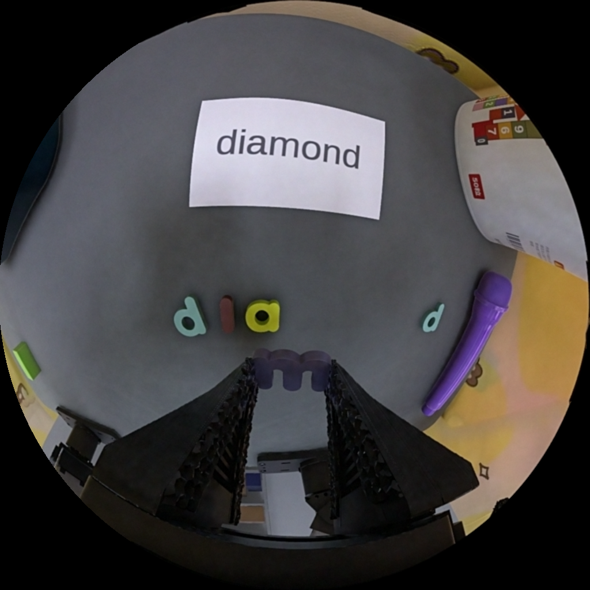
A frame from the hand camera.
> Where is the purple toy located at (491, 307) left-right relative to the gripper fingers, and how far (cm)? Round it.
21 centimetres to the right
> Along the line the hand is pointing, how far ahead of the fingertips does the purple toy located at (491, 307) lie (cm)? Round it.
6 centimetres
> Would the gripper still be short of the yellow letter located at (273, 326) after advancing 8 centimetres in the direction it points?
Nope
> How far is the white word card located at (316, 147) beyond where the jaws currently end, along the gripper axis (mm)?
70 millimetres
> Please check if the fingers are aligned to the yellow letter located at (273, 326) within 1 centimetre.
Nope
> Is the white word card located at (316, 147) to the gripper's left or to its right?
Right
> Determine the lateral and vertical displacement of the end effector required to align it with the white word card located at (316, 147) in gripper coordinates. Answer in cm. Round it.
1 centimetre to the right, 11 centimetres up
